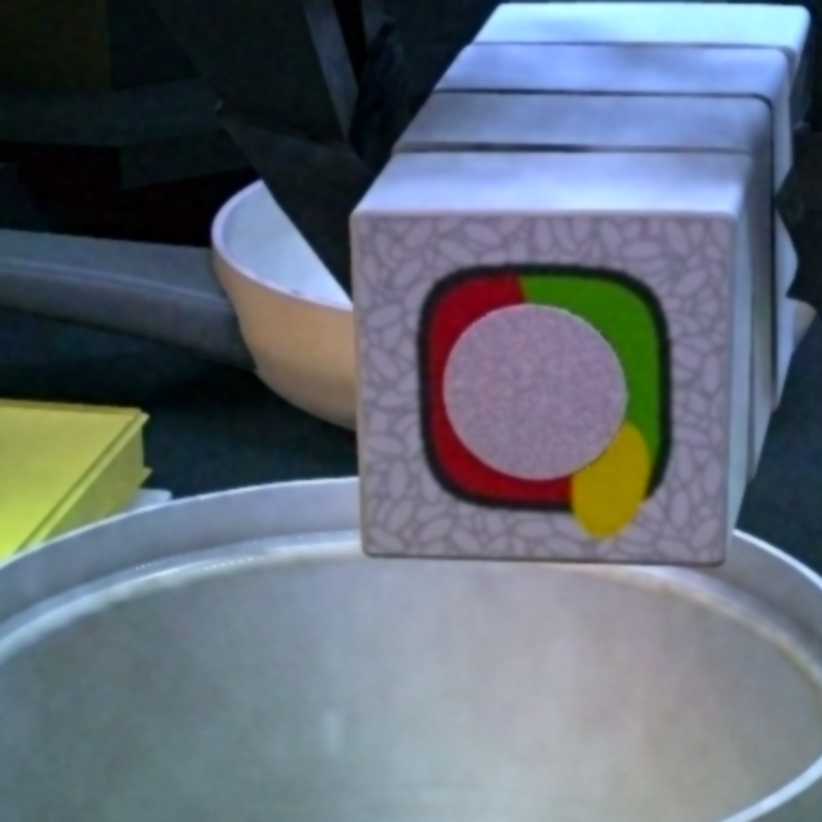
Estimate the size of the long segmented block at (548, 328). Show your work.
Actual size: about 4.0 cm
Edges: (542, 561), (554, 153)
Apparent size = sqrt((554 - 542)^2 + (561 - 153)^2) = 408 px
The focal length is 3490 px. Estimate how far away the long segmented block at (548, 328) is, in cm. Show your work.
Depth = focal length * actual size / apparent size = 3490 * 4.0 / 408 = 34.2 cm
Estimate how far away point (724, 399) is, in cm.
33.1
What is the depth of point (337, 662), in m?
0.467
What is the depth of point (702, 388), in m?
0.331
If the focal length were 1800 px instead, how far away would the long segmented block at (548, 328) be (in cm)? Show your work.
Depth = focal length * actual size / apparent size = 1800 * 4.0 / 408 = 17.6 cm
